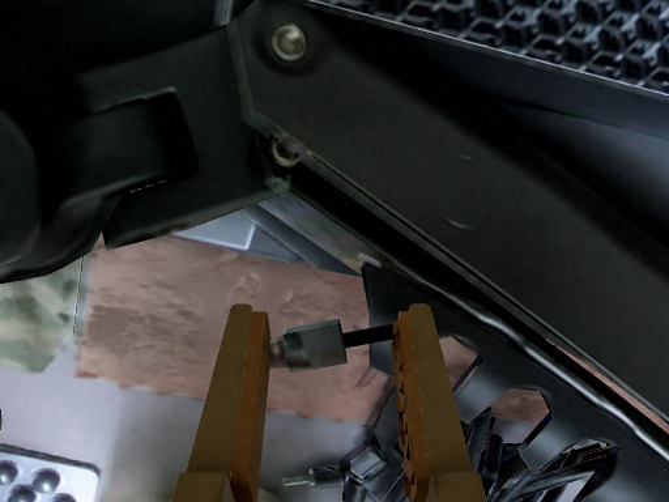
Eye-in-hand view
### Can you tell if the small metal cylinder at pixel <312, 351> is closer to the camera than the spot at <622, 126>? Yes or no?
Yes.

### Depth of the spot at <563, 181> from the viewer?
Approx. 14.8cm.

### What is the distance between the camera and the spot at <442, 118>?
Approx. 13.7cm.

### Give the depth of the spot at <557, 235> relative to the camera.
Approx. 14.0cm.

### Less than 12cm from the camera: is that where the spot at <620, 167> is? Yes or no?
No.

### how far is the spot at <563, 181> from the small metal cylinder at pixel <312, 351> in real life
Approx. 8.4cm.

